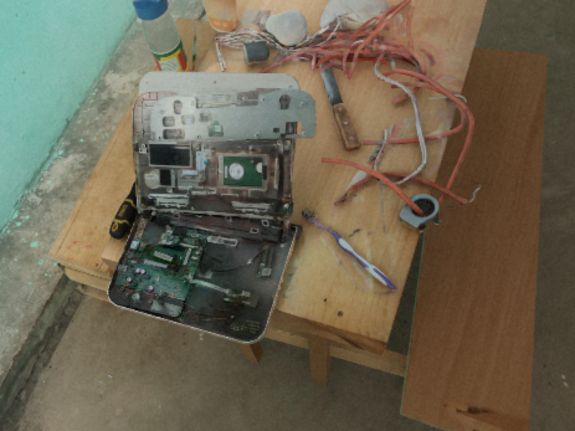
Input: Okay, the knife near (352, 139) versus the white rounded slab near (360, 8): which one's closer to the camera?
Output: the knife
Input: Okay, the point at (460, 380) versus the point at (206, 291): which one's closer to the camera?
Output: the point at (206, 291)
Input: Okay, the point at (549, 378) versus the silver metal plate near (257, 117): which one's closer to the camera?
Output: the silver metal plate near (257, 117)
Input: Okay, the point at (261, 294) versus the point at (389, 411): which one's closer to the camera?
Output: the point at (261, 294)
Input: In this photo, does the point at (62, 353) lie less than 300 centimeters from the point the shot was taken from? (Y/N)
Output: Y
Input: How far does the camera sit from the point at (225, 403)?
Output: about 136.6 centimeters
Input: If you measured straight from the knife near (352, 139) to the white rounded slab near (360, 8) with a ruler, what would you get?
Output: about 29.6 centimeters
